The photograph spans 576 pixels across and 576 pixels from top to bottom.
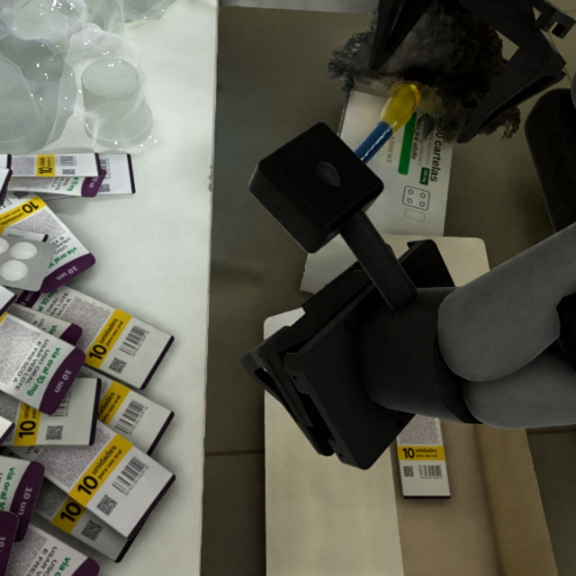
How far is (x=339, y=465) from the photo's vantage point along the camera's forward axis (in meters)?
0.443

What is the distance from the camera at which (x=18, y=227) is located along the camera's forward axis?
40.8cm

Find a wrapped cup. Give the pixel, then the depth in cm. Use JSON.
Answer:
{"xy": [98, 101], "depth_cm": 41.6}

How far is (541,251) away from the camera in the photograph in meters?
0.216

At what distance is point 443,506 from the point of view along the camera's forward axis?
499 millimetres

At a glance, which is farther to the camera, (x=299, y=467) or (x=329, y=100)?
(x=329, y=100)

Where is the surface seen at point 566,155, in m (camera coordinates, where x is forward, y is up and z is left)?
(0.583, 0.128, -0.269)

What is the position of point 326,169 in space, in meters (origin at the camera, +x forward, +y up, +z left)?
(0.247, 0.048, -0.016)

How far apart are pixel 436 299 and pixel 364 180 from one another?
0.058 meters

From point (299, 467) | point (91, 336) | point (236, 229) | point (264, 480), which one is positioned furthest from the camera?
point (236, 229)

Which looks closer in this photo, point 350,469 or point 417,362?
point 417,362

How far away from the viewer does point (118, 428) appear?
0.357 m

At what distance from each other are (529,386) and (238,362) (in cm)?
34.6

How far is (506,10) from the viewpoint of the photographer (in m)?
0.374

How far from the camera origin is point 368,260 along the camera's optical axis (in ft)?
0.831

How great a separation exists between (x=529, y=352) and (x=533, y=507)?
10.43 inches

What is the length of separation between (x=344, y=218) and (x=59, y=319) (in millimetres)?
222

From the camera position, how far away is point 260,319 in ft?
1.862
